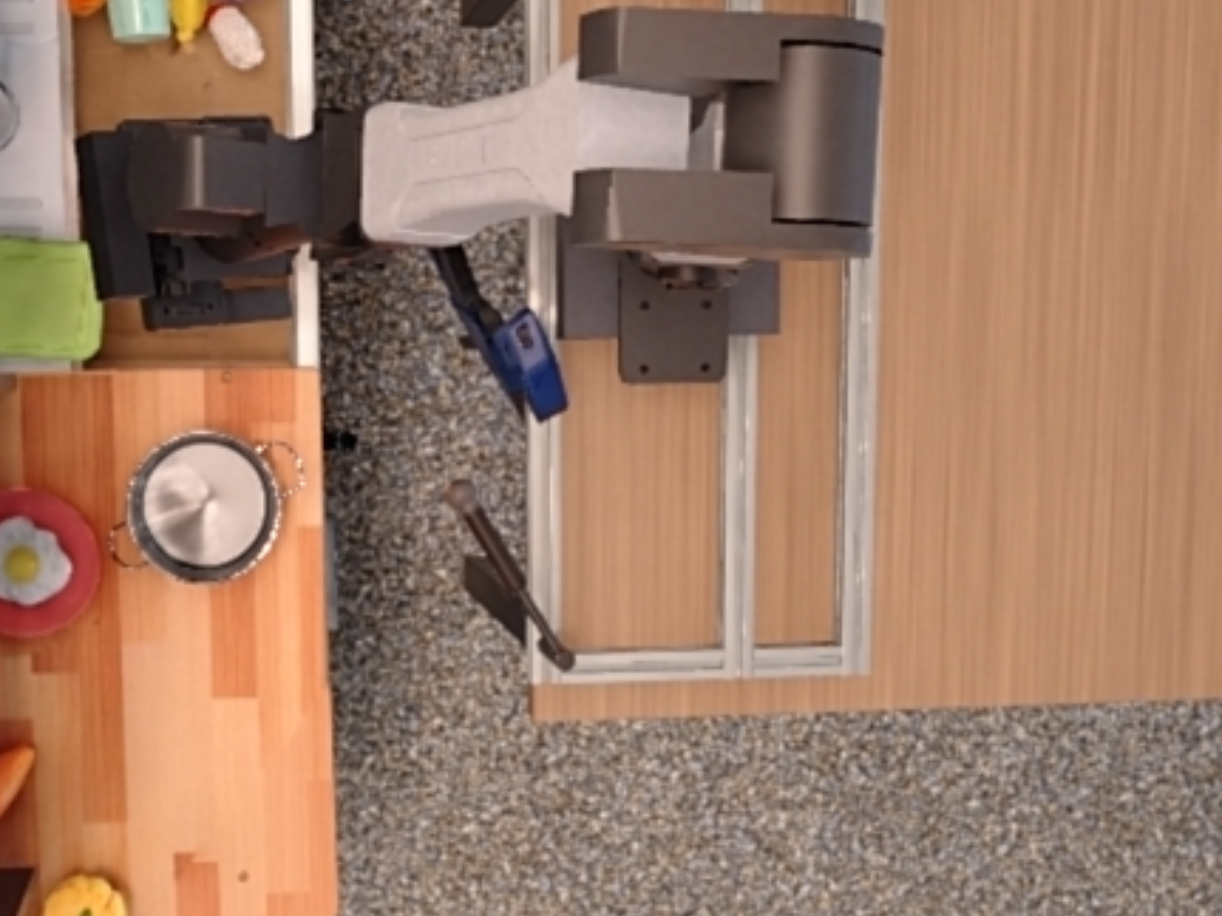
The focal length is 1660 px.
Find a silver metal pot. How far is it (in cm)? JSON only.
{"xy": [225, 528], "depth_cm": 108.4}
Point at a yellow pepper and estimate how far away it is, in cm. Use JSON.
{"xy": [75, 903], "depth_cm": 106.3}
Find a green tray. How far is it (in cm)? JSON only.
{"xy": [4, 276], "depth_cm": 104.6}
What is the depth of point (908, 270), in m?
1.115
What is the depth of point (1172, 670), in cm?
116.8
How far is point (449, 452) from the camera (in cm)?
163.2
